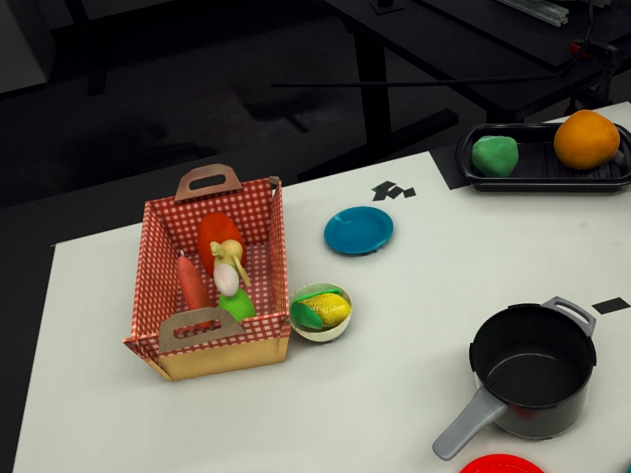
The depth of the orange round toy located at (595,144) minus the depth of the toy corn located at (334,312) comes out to 5 in.
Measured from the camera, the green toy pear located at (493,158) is 35 in away.
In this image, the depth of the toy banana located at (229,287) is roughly 28 in.
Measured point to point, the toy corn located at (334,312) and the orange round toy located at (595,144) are 17 in apart.
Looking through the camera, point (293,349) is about 30 in away.
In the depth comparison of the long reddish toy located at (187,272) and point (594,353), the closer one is point (594,353).
